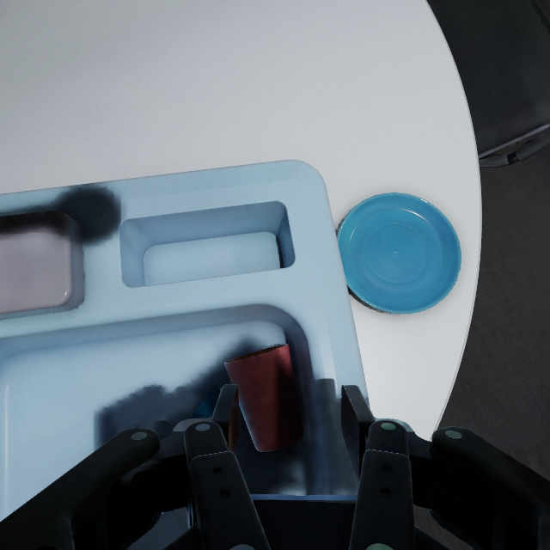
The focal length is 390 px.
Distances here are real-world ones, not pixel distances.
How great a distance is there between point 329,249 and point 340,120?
0.176 m

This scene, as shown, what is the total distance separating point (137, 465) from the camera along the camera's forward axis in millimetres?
110

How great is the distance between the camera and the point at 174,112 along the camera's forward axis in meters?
0.339

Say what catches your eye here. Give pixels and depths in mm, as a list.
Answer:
- blue plate (406, 270): 309 mm
- reddish cup (278, 412): 218 mm

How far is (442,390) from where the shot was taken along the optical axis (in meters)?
0.293

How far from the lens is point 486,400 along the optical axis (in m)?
1.311

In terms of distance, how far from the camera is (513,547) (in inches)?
3.83

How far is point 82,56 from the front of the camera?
0.349 metres

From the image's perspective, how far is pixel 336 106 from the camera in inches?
13.48

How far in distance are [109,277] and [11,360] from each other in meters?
0.104

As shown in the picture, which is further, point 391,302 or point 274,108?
point 274,108

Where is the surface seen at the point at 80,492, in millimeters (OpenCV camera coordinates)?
(-46, 52, 92)

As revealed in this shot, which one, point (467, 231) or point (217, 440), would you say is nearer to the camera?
point (217, 440)

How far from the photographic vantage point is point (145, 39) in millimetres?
353

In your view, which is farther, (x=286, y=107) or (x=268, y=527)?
(x=286, y=107)

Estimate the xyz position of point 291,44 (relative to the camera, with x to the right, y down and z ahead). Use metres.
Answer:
(0.015, -0.211, 0.355)

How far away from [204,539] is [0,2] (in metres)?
0.481

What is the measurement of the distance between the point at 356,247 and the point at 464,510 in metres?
0.218
